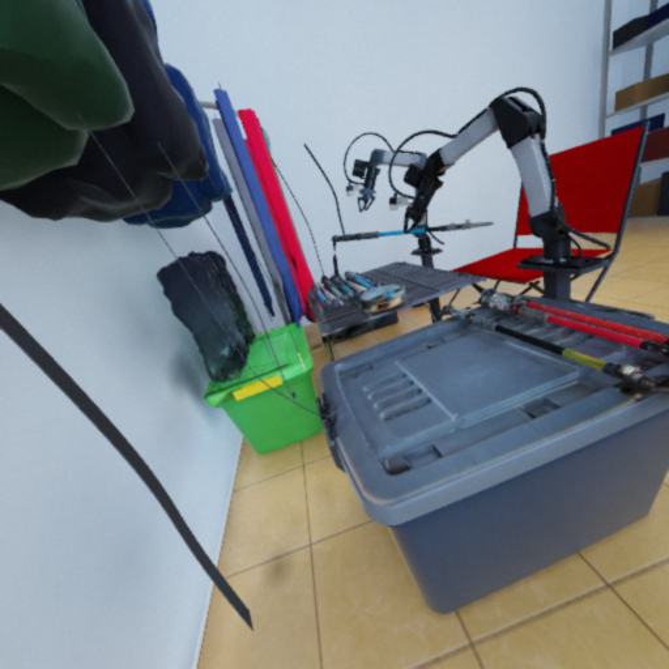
Query: Is the red hiking pole at column 549, row 318 out past 10 inches from the camera? True or false?
Result: True.
Query: Work out how far the grey storage case at column 518, row 529 is from the camera's viewpoint. Tell me briefly.
Result: Roughly 19.9 inches.
Query: What depth does the camera see point column 640, row 316 at? Tell me briefly.
Result: Around 23.7 inches.
Query: Which one is closer up, point column 444, row 518 or point column 448, row 610? Tell me briefly.
Result: The nearer one is point column 444, row 518.
Query: Distance, the grey storage case at column 518, row 529 to the red hiking pole at column 549, row 318? Tell me briefly.
Result: I get 17.7 inches.
Query: Depth check: which is nearer the camera, point column 339, row 374 or point column 358, row 335? Tell me briefly.
Result: The nearer one is point column 339, row 374.
Query: depth from camera for point column 486, row 404
Tell me briefly.
Result: 20.0 inches, roughly.
Query: What distance is point column 642, row 148 from the camera at? Tell me briefly.
Result: Looks like 38.3 inches.
